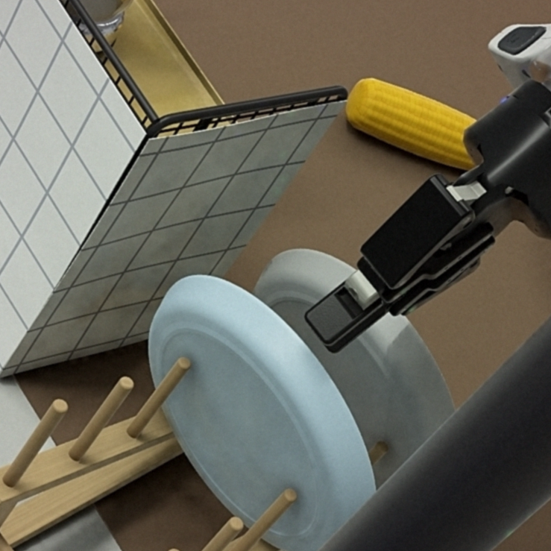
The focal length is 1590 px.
Query: What distance separates the yellow corn cob near (435,141) from the camera? Use a full sentence.
Result: From the viewpoint of this photo, the yellow corn cob near (435,141) is 136.2 cm away.
Query: Find the distance between the wooden plate rack near (142,436) and the camera. Use a full sentence.
Result: In this image, the depth of the wooden plate rack near (142,436) is roughly 97.1 cm.
Query: What distance separates the surface at (72,384) from the camera? Use a full sentence.
Result: The camera's distance to the surface at (72,384) comes out to 105.5 cm.
Query: Does the camera see the surface at (397,27) at a greater distance than the surface at (99,255)?
Result: Yes
Query: Range to the surface at (221,550)? Use a full sentence.
Result: The surface at (221,550) lies at roughly 85.6 cm from the camera.
Query: Which one is farther, camera-wise: the surface at (189,238) or the surface at (358,156)? Use a full sentence.
Result: Of the pair the surface at (189,238) and the surface at (358,156), the one farther out is the surface at (358,156).
Query: Estimate depth: the surface at (159,93). Use a full sentence.
Result: The depth of the surface at (159,93) is 103.9 cm.
Query: How long would a straight line from the wooden plate rack near (142,436) to the yellow corn cob near (435,141) be? Use a full sentence.
Result: Measured point to point, the wooden plate rack near (142,436) and the yellow corn cob near (435,141) are 49.6 cm apart.
